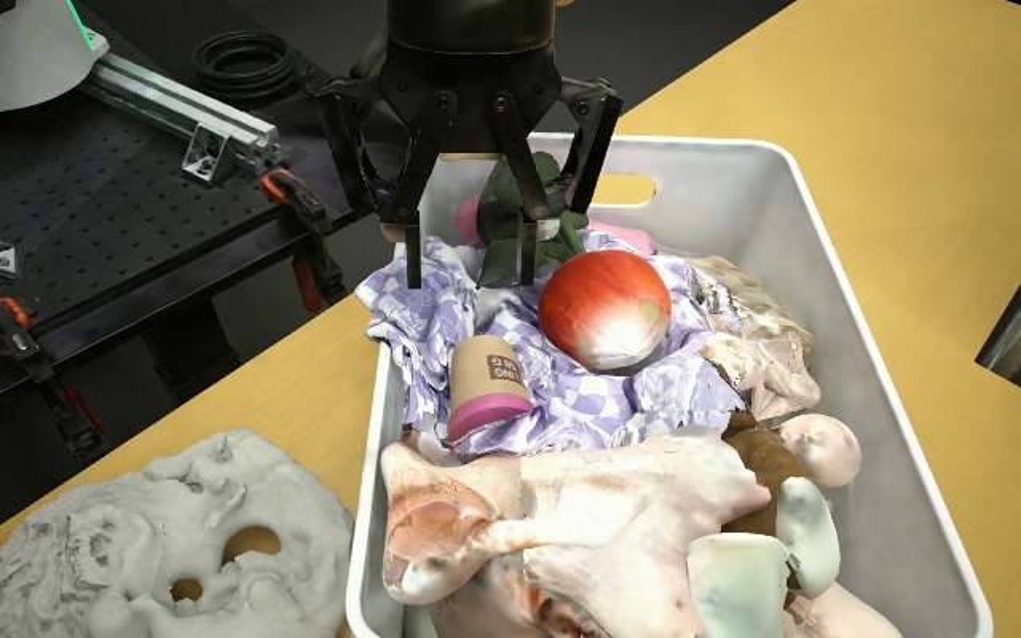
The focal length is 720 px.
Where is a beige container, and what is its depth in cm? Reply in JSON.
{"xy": [471, 364], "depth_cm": 39.9}
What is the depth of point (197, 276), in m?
0.659
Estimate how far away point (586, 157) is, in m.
0.344
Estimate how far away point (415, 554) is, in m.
0.311
